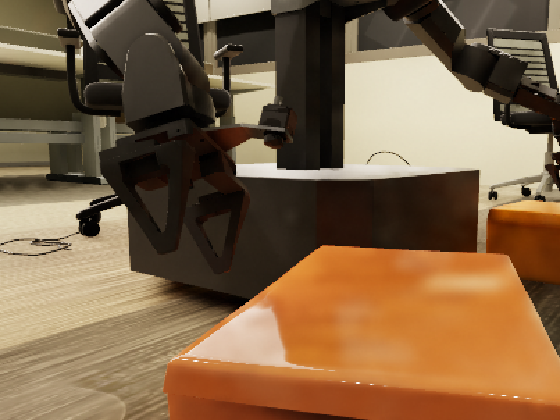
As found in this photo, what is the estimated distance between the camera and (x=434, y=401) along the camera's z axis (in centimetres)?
28.4

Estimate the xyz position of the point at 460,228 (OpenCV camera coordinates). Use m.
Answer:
(0.388, 0.040, 1.066)

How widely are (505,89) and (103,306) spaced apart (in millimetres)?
1120

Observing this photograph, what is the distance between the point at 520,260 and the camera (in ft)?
3.768

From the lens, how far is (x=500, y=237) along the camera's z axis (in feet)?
3.859

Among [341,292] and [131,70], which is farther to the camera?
[341,292]

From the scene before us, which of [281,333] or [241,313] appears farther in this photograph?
[241,313]

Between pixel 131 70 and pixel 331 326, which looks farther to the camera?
pixel 131 70

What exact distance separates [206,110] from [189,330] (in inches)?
20.60

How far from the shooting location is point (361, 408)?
0.296 metres

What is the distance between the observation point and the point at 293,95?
1.070 metres

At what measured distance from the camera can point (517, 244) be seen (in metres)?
1.148

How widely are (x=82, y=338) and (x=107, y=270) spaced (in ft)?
1.562

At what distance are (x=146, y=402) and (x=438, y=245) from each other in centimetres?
60.6

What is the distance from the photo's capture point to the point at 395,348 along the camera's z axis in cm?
34.7

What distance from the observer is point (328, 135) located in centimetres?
113.6

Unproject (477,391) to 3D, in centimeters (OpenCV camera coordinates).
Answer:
(11.2, 10.3, 28.0)
